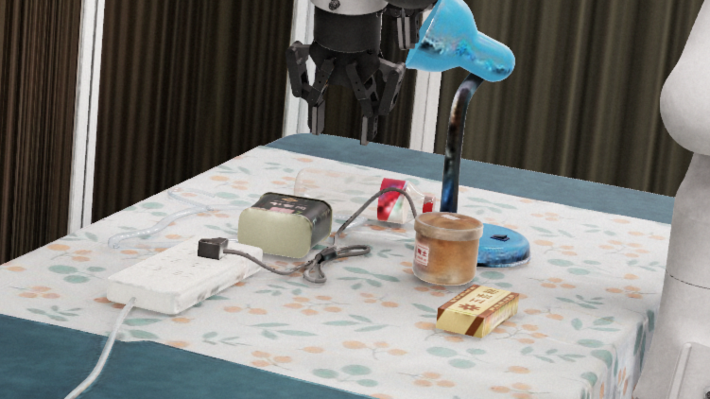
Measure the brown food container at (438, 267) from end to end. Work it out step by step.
Actual size: about 7.6 cm
Endpoints: (413, 256), (476, 263)
Apparent size = sqrt((476 - 413)^2 + (263 - 256)^2) = 63 px
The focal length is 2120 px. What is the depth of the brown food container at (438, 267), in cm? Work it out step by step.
Distance = focal length * actual size / apparent size = 2120 * 7.6 / 63 = 255.7 cm
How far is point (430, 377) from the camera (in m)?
2.22
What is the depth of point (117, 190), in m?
3.01
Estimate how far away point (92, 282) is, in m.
2.41
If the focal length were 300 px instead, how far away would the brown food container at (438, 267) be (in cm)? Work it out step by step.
Distance = focal length * actual size / apparent size = 300 * 7.6 / 63 = 36.2 cm
